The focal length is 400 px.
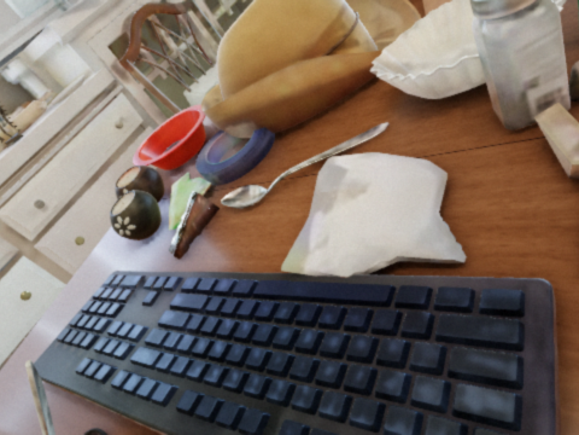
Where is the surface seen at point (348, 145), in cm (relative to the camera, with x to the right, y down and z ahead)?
(6.0, -7.4, 41.2)

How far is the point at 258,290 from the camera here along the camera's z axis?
12.31 inches

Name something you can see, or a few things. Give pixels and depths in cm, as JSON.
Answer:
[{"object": "glass jar", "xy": [515, 94], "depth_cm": 29.3}, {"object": "wooden chair", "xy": [134, 36], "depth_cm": 137.5}, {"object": "silver spoon", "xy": [241, 197], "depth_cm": 45.7}, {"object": "red bowl", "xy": [175, 139], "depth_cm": 68.6}]

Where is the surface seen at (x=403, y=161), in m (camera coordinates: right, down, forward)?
(0.095, -0.047, 0.335)

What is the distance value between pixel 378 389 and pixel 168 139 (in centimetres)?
58.6

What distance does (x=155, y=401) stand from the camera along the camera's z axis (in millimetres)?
275

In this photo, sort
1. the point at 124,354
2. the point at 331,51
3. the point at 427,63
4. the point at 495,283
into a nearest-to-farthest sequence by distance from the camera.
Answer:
the point at 495,283
the point at 124,354
the point at 427,63
the point at 331,51

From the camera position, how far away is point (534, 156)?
11.46 inches

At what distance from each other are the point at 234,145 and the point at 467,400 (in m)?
0.459

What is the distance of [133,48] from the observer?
137.0 cm

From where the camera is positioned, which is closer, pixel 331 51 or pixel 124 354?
pixel 124 354

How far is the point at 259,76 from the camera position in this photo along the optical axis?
1.619 ft

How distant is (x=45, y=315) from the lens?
51.7 centimetres

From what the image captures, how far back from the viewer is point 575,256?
0.755 feet

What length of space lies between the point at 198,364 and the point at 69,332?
216 millimetres

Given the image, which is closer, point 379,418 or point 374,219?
point 379,418

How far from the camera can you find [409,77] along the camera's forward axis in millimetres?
363

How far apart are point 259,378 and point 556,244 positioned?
7.71 inches
